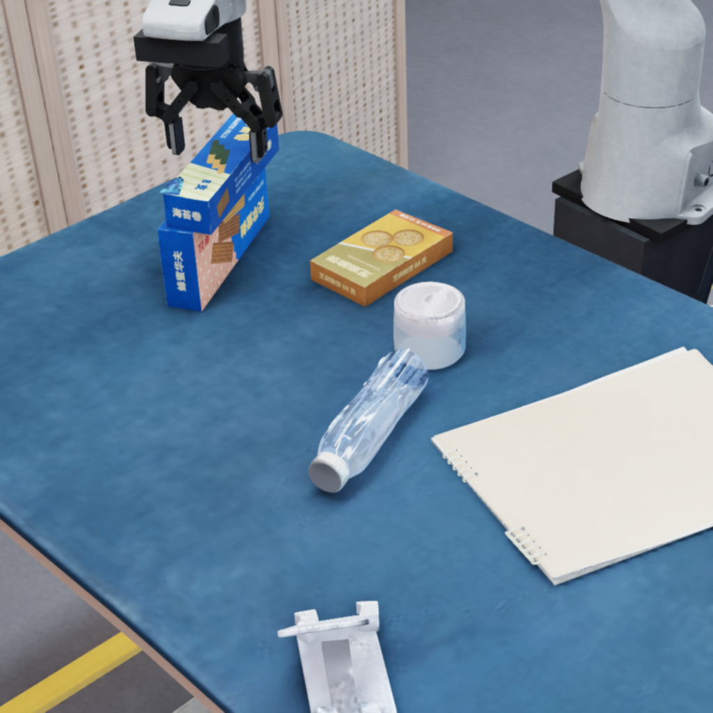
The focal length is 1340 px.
Planning a pinch grasp on the clear plastic bottle seen at (363, 420): how wide is it?
Answer:
0.05 m
Not the pixel distance, the real one: how far is the clear plastic bottle seen at (363, 420) from the white phone stand seen at (356, 672)?
Answer:
0.26 m
Please compare the white phone stand seen at (356, 672) and the flat beige stationery seen at (619, 478) and say which is nearer to the camera.
Answer:
the white phone stand
How far is the round container seen at (441, 301) to the flat beige stationery seen at (619, 478)?
Answer:
0.26 m
